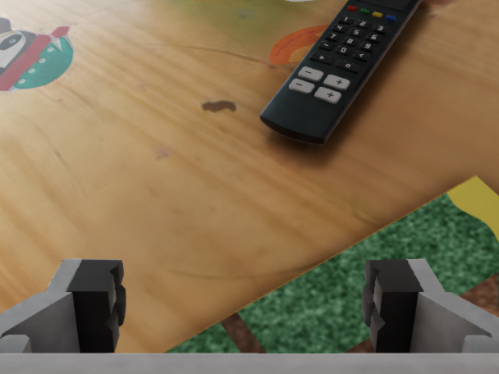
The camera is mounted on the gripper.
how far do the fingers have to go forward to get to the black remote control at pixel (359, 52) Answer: 7 in
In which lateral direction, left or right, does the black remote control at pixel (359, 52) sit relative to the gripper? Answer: right
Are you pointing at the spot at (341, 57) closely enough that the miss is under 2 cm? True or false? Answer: false
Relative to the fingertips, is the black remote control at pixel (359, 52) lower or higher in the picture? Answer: higher
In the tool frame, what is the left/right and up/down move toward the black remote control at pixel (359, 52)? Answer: right by 3 in / up by 1 in
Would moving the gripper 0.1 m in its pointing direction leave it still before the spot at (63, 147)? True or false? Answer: true
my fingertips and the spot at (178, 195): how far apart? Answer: 5 in
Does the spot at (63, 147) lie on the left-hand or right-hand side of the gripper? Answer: left
